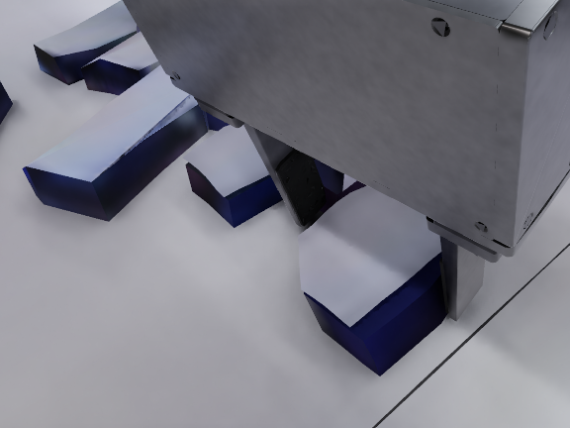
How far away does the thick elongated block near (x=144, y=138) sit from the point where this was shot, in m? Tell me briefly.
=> 0.366 m from the camera.
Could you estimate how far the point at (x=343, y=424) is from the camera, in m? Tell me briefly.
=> Looks like 0.238 m.
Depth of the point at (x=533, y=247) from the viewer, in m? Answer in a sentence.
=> That's 0.298 m.
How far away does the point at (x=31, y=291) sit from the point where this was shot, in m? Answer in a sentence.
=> It's roughly 0.311 m from the lens.
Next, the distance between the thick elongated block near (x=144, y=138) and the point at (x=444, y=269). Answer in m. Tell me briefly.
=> Roughly 0.217 m.
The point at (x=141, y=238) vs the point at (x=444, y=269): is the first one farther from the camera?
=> yes
